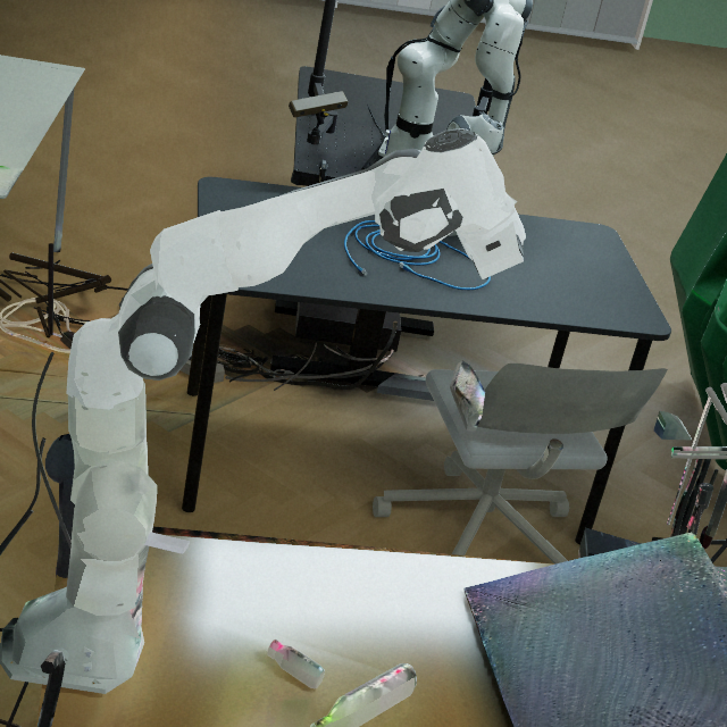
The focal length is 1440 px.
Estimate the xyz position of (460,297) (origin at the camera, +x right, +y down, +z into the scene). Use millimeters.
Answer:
(264, -180, 3900)

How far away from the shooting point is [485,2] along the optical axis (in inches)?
159.66

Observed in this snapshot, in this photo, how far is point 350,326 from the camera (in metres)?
5.026

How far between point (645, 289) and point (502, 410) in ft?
2.461

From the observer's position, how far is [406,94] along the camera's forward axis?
14.434 ft

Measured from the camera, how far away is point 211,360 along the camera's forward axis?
12.585 feet

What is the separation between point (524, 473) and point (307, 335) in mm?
1367

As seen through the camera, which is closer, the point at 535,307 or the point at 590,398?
the point at 590,398

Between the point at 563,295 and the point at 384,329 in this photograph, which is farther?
the point at 384,329

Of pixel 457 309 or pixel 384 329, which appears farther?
pixel 384 329

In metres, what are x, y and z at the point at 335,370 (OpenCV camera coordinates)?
(-0.094, 0.025, 4.842)

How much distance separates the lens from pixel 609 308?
4.003 m

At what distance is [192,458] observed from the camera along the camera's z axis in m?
3.995

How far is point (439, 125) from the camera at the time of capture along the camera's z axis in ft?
16.322

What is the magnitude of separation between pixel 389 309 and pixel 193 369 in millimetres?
1010

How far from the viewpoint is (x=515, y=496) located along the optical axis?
4228mm

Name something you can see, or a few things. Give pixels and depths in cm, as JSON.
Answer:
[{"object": "blue cable", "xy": [376, 252], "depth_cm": 402.0}, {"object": "chair", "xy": [482, 411], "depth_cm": 356.4}]

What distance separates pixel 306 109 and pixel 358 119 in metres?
0.708
